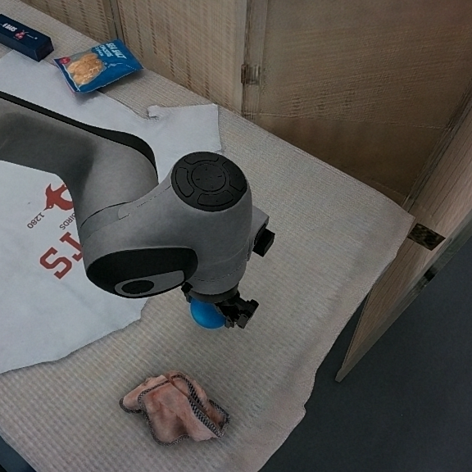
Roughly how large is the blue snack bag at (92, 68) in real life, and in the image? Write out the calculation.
Actual size ≈ 15.9 cm
Edge pixels: (63, 77), (134, 56)
Apparent size = √((134 - 63)² + (77 - 56)²) = 74 px
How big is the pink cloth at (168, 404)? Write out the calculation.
Actual size ≈ 12.6 cm
Edge pixels: (145, 381), (204, 440)
Apparent size = √((204 - 145)² + (440 - 381)²) = 83 px
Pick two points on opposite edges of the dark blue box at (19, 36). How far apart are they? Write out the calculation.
Actual size ≈ 6.1 cm
Edge pixels: (13, 49), (25, 25)
Apparent size = √((25 - 13)² + (49 - 25)²) = 27 px
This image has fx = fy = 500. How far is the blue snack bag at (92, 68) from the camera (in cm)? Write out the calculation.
Depth = focal length × actual size / apparent size = 500 × 15.9 / 74 = 107.4 cm
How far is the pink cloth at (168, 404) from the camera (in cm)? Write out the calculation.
Depth = focal length × actual size / apparent size = 500 × 12.6 / 83 = 75.9 cm
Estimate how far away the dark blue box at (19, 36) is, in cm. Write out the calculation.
Depth = focal length × actual size / apparent size = 500 × 6.1 / 27 = 113.0 cm
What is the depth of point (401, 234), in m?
0.856
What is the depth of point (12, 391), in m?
0.771
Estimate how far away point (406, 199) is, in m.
1.404
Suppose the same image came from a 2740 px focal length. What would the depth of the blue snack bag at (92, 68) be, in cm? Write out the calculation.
Depth = focal length × actual size / apparent size = 2740 × 15.9 / 74 = 588.7 cm
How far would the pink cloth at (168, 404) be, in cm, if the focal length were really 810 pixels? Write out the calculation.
Depth = focal length × actual size / apparent size = 810 × 12.6 / 83 = 123.0 cm
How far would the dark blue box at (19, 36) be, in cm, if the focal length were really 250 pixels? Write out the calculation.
Depth = focal length × actual size / apparent size = 250 × 6.1 / 27 = 56.5 cm
